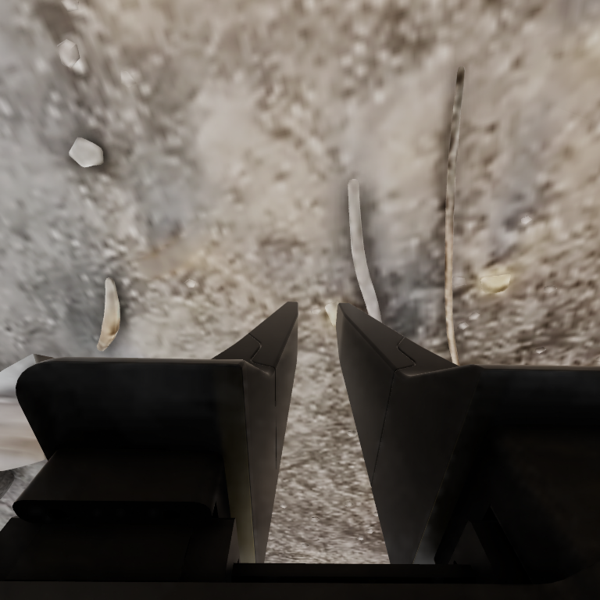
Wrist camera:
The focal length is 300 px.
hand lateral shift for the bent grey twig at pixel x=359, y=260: 2.2 cm to the right
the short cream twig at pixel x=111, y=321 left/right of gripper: left
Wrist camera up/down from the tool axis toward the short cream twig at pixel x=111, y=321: down
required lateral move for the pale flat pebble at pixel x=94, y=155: left
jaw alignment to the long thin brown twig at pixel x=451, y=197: 5.9 cm to the right, 3.8 cm up
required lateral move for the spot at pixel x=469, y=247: right
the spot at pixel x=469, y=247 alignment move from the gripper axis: 7.3 cm to the right, 1.5 cm up
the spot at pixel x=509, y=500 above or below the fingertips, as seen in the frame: below
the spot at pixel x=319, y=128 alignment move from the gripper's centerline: 0.2 cm to the right, 6.4 cm up
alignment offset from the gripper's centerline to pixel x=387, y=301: 3.9 cm to the right, 1.4 cm down
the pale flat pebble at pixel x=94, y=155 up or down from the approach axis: up
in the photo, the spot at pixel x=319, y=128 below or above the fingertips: above
